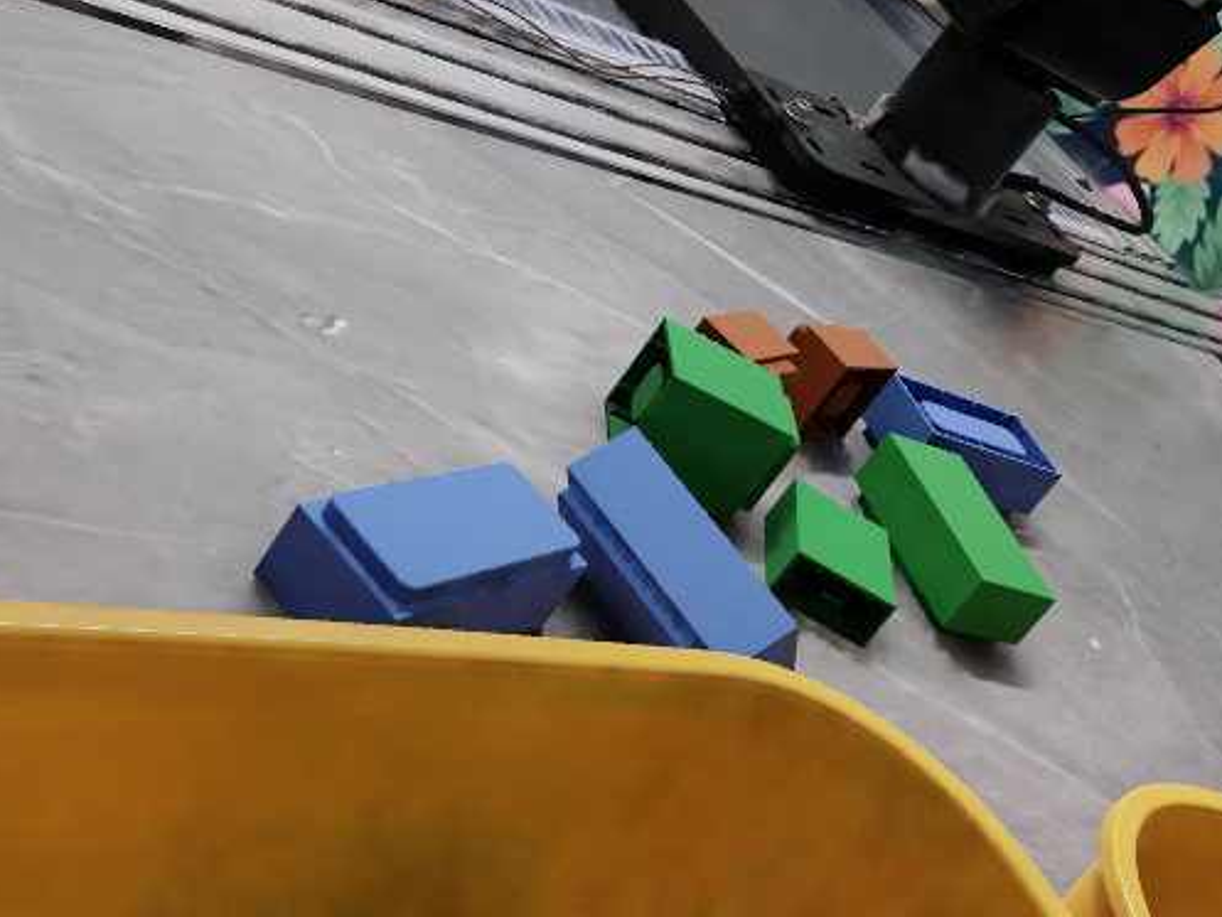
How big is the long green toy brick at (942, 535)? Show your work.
Actual size ≈ 7.2 cm
Edge pixels: (880, 442), (1014, 643)
Size in the image = √((1014 − 880)² + (643 − 442)²) = 242 px
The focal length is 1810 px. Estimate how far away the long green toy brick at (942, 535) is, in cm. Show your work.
Distance = focal length × actual size / size in the image = 1810 × 7.2 / 242 = 53.9 cm
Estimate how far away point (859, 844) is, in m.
0.323
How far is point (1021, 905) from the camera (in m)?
0.307
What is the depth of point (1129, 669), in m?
0.579
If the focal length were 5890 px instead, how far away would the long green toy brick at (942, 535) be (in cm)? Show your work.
Distance = focal length × actual size / size in the image = 5890 × 7.2 / 242 = 175.2 cm
